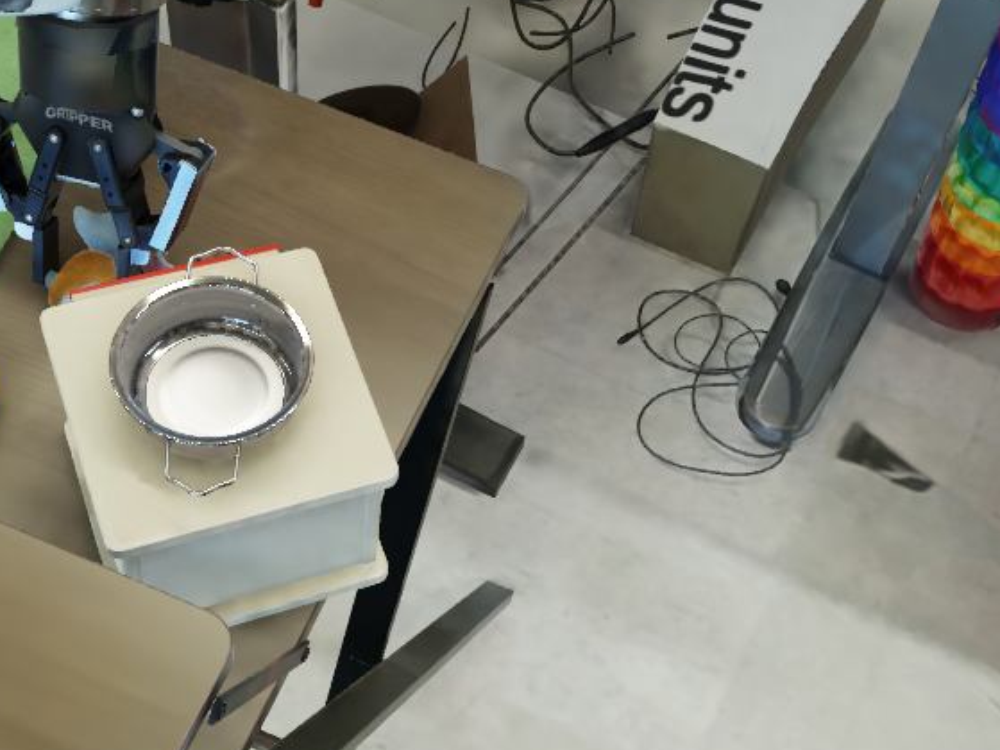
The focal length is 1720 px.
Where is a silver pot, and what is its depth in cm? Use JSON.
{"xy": [204, 333], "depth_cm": 88.5}
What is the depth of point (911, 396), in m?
1.867
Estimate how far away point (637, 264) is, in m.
1.926
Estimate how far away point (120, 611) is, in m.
0.793
